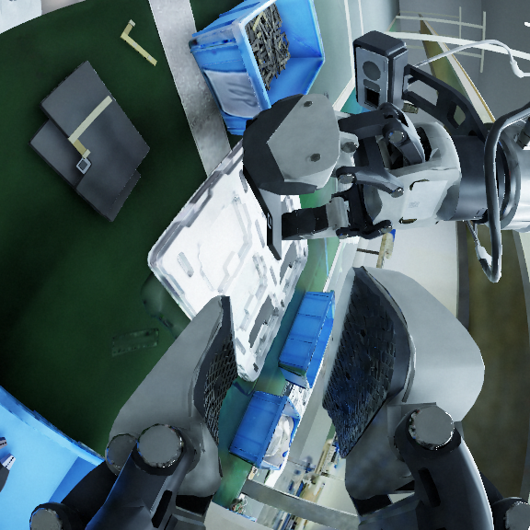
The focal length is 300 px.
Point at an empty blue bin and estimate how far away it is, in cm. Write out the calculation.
Position in the image: (318, 318)
Edges: (292, 383), (325, 291)
Size in pixels = sqrt((325 - 292)**2 + (383 - 291)**2) = 98 px
True size ~ 21.9 cm
Depth = focal length * true size / size in pixels = 300 * 21.9 / 98 = 67.0 cm
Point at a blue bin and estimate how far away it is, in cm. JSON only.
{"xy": [259, 406], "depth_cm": 47.9}
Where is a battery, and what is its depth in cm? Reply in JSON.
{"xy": [58, 154], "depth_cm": 13.7}
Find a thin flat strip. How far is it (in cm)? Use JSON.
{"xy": [106, 101], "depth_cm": 15.0}
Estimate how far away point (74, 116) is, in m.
0.134
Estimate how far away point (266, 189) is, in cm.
14.2
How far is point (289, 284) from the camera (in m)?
0.545
